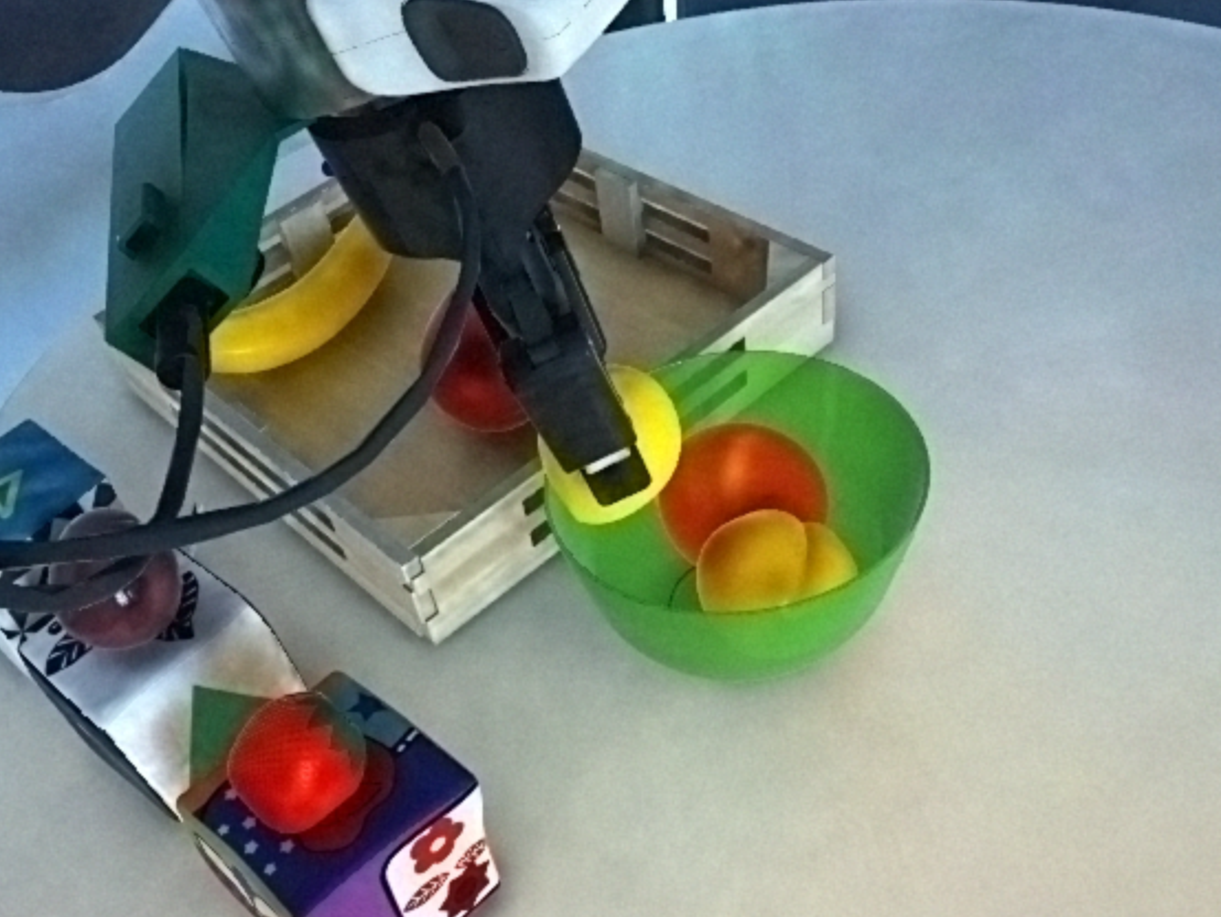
Measured across, the red fruit near (x=289, y=761) comes to 45 millimetres.
